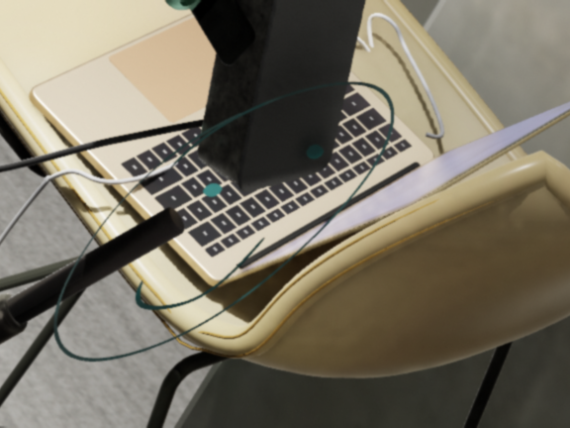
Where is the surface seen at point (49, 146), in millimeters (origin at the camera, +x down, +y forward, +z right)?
(-51, 2324, -177)

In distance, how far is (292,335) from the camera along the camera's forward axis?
2217 millimetres

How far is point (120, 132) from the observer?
2.357m

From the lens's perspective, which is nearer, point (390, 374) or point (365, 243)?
point (365, 243)

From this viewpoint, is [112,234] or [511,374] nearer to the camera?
[112,234]

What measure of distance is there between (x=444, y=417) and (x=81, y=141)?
1.924 ft

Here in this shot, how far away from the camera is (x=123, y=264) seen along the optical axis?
1825 millimetres

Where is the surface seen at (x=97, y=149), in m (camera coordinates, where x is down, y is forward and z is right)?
(-0.049, 2.332, -0.142)

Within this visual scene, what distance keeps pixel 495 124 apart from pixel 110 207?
1.415 ft

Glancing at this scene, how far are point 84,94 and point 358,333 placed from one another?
308 mm

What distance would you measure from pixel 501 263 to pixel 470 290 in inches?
1.53

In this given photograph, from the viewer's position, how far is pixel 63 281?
6.016ft

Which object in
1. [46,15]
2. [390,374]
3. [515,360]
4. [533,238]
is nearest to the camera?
[533,238]

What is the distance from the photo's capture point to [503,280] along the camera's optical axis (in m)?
2.191

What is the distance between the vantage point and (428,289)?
218.7 centimetres

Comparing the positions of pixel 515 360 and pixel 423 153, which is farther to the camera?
pixel 515 360

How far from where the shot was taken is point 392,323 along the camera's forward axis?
87.37 inches

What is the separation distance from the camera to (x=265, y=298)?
2355 mm

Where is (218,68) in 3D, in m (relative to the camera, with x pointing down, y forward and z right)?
(-0.056, 1.202, -0.026)

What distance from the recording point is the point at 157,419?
230.5 cm

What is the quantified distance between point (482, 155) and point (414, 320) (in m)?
0.155

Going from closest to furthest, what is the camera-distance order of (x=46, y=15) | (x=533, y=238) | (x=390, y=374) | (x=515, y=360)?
(x=533, y=238) < (x=390, y=374) < (x=46, y=15) < (x=515, y=360)

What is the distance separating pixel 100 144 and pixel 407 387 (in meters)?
1.042
